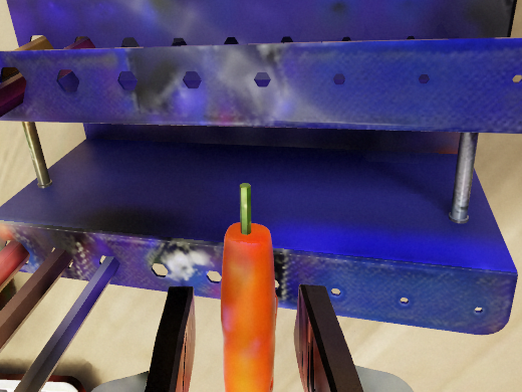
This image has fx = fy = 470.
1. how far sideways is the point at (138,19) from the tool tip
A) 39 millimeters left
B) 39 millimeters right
A
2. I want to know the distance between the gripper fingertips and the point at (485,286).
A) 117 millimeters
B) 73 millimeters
B
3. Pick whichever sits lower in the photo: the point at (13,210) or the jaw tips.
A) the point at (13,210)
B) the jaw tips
B
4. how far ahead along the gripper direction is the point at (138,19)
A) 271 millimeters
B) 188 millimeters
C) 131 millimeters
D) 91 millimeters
D
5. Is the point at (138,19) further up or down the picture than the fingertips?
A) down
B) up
B
